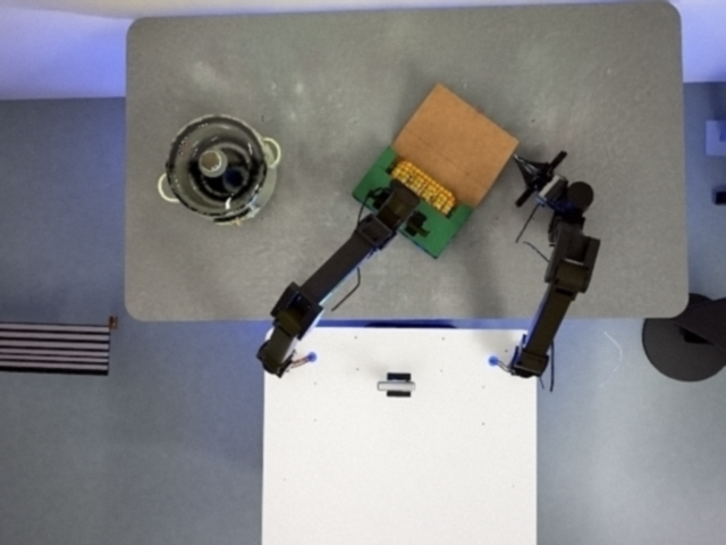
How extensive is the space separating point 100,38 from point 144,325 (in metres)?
1.02

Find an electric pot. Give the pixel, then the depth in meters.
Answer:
(248, 208), 1.892 meters

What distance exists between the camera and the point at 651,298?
193.6cm

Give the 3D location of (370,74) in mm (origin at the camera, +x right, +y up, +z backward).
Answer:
(19, 508, -2008)

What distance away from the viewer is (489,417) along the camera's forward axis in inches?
76.74

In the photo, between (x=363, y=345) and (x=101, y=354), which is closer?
(x=363, y=345)

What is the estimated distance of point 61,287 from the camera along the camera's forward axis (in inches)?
110.87

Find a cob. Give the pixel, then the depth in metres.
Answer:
(446, 192), 1.933 metres

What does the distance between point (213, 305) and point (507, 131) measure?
87.0 cm

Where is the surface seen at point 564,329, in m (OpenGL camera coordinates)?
(0.693, -0.197, -2.694)

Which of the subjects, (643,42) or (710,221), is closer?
(643,42)

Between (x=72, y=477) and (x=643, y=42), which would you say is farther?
(x=72, y=477)

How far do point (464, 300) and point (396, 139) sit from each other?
445mm

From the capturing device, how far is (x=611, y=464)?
2662 mm

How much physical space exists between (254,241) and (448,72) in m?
0.66

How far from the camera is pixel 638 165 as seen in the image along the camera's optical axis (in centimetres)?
195.3

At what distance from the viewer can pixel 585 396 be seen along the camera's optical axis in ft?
8.79

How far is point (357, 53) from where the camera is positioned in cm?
201.3

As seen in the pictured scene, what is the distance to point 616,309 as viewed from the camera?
6.366 ft
